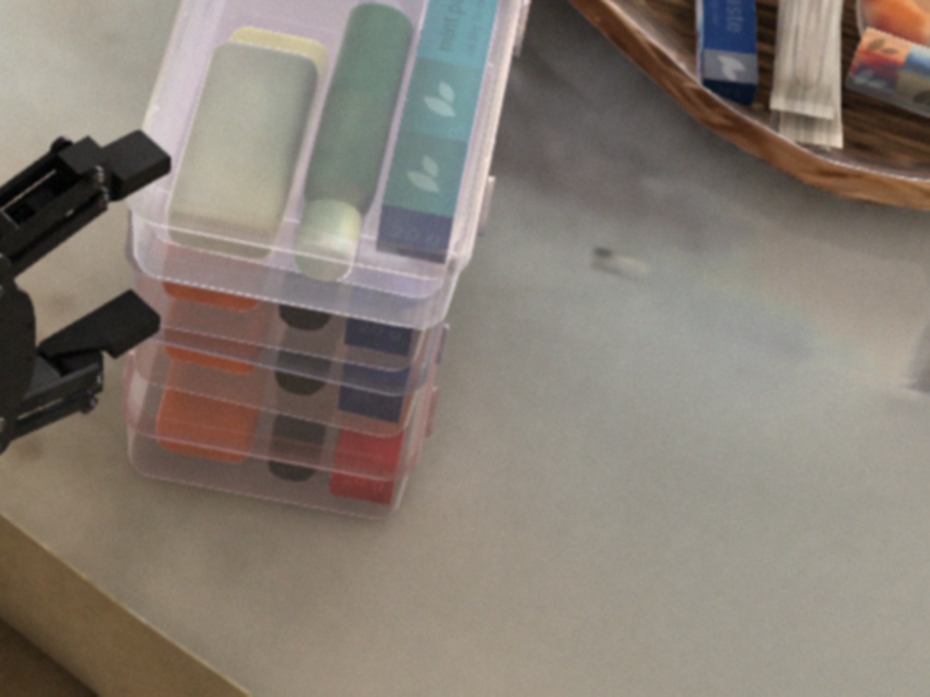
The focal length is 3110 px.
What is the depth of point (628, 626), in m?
1.10
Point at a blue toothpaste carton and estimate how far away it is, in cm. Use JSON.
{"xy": [717, 41], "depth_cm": 125.0}
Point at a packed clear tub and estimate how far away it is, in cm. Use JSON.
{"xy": [312, 375], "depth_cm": 107.1}
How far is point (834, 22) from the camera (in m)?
1.24
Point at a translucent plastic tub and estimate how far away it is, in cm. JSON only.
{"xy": [163, 439], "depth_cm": 110.2}
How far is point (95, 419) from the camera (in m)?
1.15
